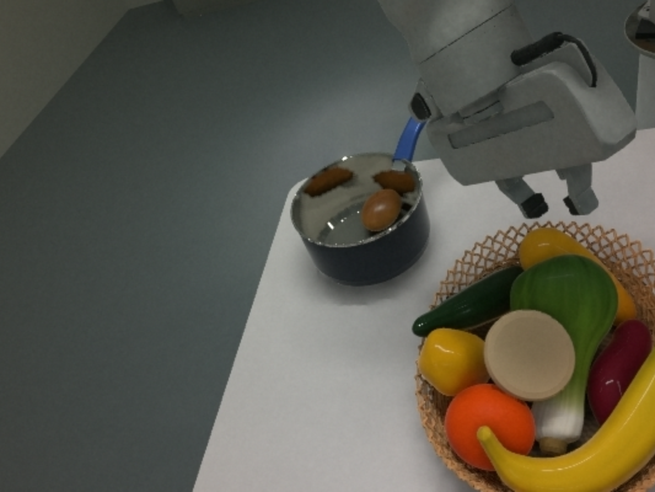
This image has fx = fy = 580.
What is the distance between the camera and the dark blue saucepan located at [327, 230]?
~32.1 in

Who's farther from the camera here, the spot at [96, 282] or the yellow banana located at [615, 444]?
the spot at [96, 282]

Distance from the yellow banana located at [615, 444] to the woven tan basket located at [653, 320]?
~6.6 in

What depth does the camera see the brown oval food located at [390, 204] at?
~30.1 in

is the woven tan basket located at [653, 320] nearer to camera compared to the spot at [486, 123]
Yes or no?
no

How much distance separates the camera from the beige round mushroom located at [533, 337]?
~19.9 in

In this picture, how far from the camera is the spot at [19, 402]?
~72.8 in

